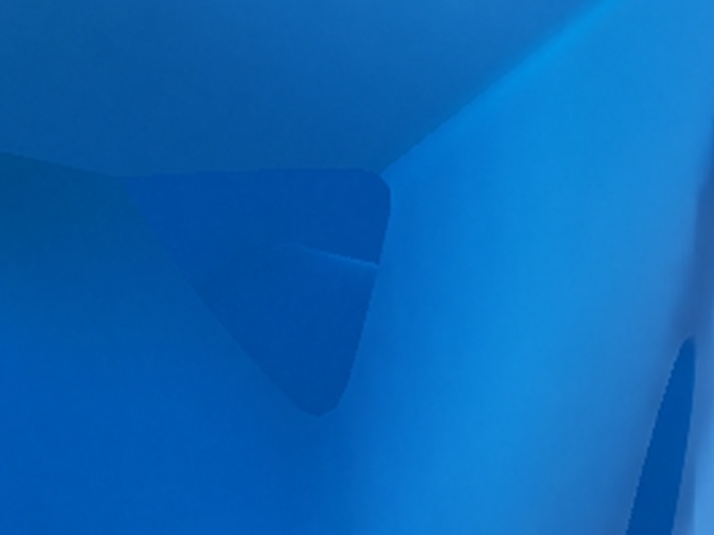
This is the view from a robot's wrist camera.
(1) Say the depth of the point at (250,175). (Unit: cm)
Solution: 8.5 centimeters.
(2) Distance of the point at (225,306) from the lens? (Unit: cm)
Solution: 8.0 centimeters.
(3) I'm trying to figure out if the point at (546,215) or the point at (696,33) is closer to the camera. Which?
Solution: The point at (546,215).
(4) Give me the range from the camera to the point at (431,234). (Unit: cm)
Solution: 2.0 centimeters.
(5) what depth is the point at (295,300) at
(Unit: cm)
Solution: 8.0 centimeters.
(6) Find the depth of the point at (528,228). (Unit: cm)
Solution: 2.7 centimeters.
